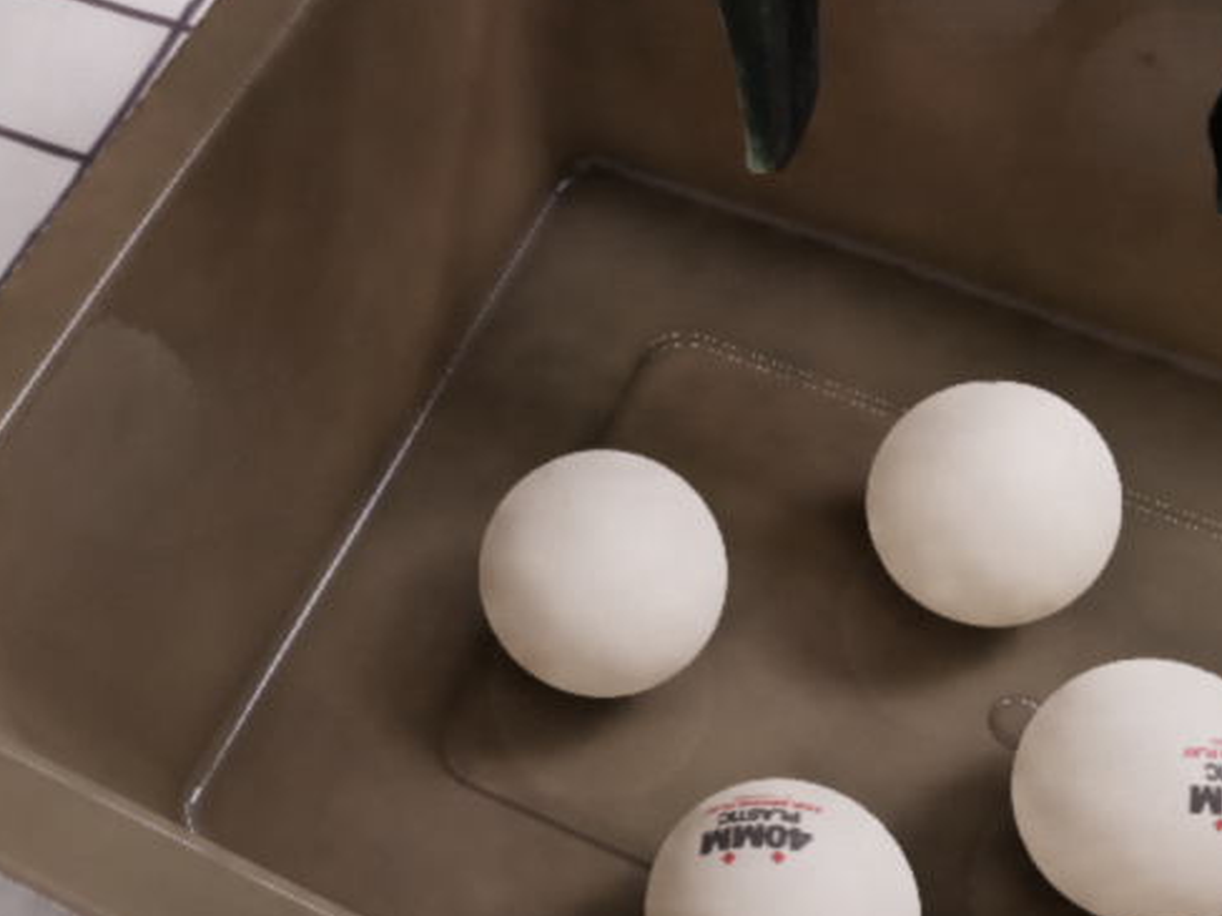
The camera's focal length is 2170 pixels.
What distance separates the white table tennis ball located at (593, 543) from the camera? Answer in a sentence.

The white table tennis ball located at (593, 543) lies at roughly 33.6 centimeters from the camera.

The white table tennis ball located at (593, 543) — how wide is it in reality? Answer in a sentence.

To grasp the white table tennis ball located at (593, 543), the gripper must open about 3.9 centimeters.

